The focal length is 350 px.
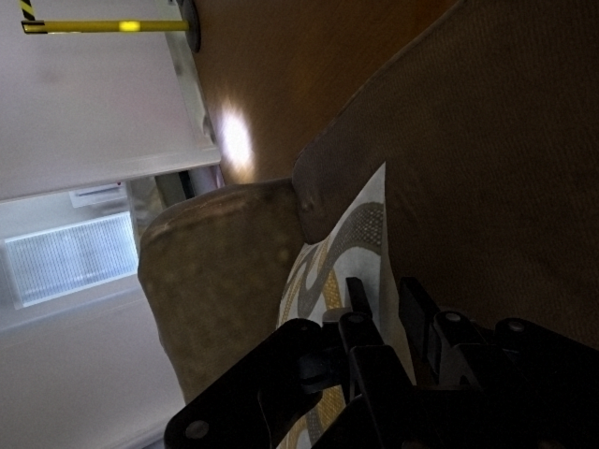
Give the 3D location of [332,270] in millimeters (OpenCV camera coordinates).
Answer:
(18, 26, 192)

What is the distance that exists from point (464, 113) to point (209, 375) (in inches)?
20.42

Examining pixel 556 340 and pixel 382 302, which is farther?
pixel 382 302

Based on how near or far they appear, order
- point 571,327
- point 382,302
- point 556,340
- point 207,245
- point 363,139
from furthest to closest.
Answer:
1. point 207,245
2. point 363,139
3. point 571,327
4. point 382,302
5. point 556,340

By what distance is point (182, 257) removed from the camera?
22.00 inches

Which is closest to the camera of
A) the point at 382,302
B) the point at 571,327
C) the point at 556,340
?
the point at 556,340

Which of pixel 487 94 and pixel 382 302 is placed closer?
pixel 382 302

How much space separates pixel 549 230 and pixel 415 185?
0.422 feet

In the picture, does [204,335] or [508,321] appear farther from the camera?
[204,335]

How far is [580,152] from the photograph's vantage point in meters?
0.229

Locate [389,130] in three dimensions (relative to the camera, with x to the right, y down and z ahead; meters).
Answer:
(0.096, -0.100, 0.368)

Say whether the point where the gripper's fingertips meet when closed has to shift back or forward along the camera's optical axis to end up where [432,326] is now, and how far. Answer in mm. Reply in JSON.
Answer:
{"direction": "back", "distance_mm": 41}

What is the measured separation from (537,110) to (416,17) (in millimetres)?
763

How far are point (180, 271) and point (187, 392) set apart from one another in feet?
0.677

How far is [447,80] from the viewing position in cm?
29.7

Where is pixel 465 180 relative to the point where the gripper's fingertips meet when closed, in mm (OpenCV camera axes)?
(110, -74, 142)

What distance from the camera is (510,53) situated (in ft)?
0.820

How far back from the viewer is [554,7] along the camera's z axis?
0.726 ft

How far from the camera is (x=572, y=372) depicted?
3.85 inches

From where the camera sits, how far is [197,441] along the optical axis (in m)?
0.074

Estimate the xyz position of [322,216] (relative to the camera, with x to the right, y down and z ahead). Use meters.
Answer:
(0.035, -0.012, 0.534)

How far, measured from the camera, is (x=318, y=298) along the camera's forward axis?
0.687ft

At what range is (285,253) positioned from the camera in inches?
23.59

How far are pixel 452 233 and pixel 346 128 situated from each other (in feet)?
0.604

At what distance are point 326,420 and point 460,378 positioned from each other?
106 mm

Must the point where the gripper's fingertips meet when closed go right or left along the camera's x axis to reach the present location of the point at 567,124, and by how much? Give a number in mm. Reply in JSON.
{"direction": "right", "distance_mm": 141}

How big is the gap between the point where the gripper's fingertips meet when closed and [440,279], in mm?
233
